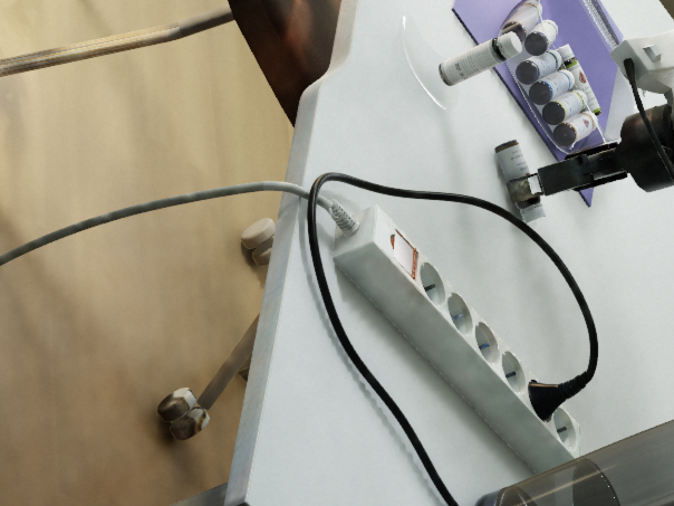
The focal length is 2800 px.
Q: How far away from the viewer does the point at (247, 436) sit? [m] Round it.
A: Its depth is about 2.1 metres.
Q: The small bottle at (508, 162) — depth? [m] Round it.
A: Its depth is about 2.6 metres.
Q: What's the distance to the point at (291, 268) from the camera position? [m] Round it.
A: Roughly 2.2 metres from the viewpoint.
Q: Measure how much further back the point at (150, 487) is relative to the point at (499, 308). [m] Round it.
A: Estimated 0.8 metres.
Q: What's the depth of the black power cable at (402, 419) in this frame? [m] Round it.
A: That's 2.3 metres.
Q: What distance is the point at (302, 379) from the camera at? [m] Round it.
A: Estimated at 2.2 metres.
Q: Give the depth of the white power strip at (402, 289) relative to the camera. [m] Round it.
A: The camera is 2.3 metres from the white power strip at (402, 289).
